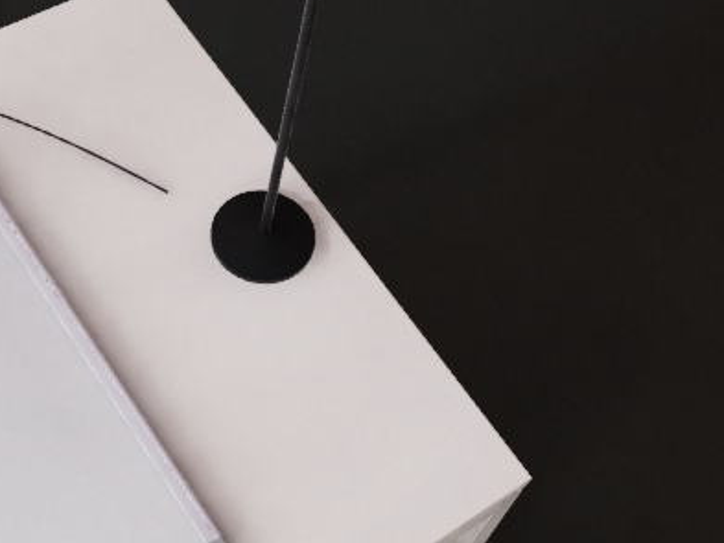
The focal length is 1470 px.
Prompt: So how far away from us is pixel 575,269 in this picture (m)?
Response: 2.61

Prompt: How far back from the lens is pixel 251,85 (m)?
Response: 2.69

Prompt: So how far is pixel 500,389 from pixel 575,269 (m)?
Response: 0.29

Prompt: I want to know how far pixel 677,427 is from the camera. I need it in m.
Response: 2.49

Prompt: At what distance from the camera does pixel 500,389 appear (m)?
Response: 2.47

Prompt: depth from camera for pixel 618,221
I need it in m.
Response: 2.68

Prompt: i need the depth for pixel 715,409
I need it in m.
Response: 2.52

